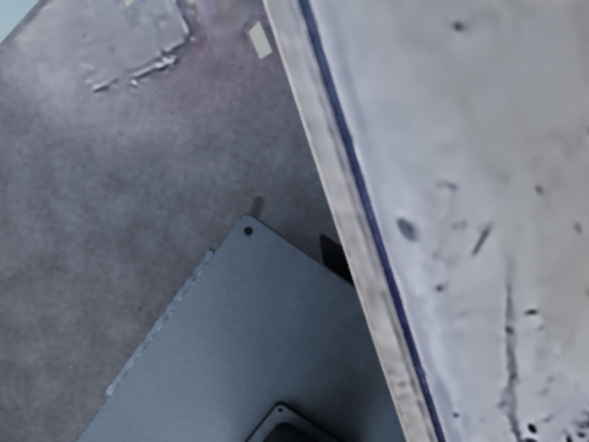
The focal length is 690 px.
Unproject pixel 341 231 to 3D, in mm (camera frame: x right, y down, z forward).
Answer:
(20, 5, 298)

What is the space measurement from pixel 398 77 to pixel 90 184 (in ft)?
3.325

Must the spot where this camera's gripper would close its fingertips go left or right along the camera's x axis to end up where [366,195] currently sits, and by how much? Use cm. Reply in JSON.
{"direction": "right", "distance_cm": 2.8}

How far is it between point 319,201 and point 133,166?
0.328 metres

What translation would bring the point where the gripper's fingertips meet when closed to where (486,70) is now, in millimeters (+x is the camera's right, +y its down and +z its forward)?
(74, -70, 177)

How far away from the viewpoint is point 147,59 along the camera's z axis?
1.146 meters

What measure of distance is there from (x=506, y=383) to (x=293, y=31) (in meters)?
0.182

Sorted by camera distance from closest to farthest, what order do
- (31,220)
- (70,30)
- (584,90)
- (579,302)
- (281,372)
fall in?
(584,90) → (579,302) → (281,372) → (70,30) → (31,220)

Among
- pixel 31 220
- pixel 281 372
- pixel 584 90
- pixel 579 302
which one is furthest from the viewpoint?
pixel 31 220

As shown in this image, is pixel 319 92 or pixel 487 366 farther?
pixel 487 366

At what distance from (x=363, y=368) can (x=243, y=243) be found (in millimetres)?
247

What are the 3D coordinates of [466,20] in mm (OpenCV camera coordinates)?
(68, -79, 269)

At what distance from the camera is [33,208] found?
4.016ft

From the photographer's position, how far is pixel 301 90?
0.925ft

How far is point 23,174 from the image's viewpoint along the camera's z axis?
3.964ft

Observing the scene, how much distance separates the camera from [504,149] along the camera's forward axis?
282 millimetres

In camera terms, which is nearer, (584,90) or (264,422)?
(584,90)

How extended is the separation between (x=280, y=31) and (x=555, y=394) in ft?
0.663

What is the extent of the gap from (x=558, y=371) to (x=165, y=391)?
0.765 m

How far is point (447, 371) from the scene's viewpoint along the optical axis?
311 millimetres

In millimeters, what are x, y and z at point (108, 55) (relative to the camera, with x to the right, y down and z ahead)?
(-307, -273, 1147)

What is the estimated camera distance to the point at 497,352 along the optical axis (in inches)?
12.09

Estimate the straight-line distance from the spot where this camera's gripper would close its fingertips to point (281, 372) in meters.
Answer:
0.900

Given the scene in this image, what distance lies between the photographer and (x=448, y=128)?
0.281 meters

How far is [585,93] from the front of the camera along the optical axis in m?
0.275

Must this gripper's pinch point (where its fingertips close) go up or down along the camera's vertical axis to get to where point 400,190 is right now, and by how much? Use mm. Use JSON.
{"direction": "up", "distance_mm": 22}
